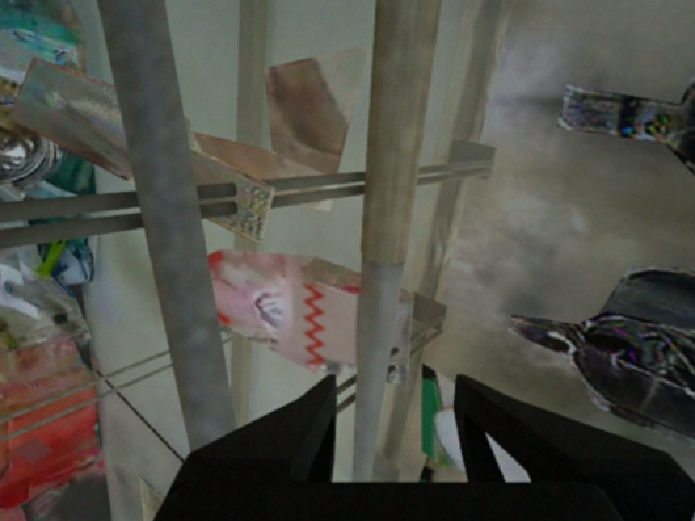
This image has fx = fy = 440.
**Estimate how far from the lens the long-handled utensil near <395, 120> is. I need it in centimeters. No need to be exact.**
17

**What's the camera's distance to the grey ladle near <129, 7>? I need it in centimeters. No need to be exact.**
9

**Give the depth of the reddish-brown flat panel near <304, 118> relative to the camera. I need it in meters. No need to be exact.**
0.25

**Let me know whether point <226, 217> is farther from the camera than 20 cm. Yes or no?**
no

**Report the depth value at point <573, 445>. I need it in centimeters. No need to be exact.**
8

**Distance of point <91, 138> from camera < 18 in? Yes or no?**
yes

